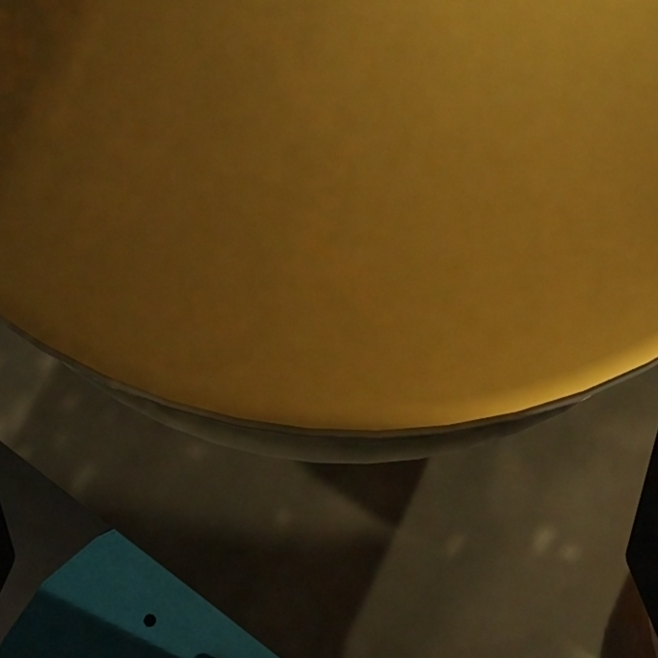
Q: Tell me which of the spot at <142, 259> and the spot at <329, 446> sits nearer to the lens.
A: The spot at <142, 259>.
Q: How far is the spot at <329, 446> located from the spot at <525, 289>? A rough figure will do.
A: 3 centimetres.
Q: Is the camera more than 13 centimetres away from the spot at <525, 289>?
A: No.
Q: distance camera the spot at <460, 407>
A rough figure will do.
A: 6 centimetres.
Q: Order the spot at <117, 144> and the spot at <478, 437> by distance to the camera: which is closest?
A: The spot at <117, 144>.
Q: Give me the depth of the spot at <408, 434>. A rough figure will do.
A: 6 centimetres.
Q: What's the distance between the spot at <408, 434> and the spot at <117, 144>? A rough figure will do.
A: 3 centimetres.
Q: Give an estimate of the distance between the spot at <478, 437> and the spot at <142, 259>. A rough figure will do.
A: 4 centimetres.
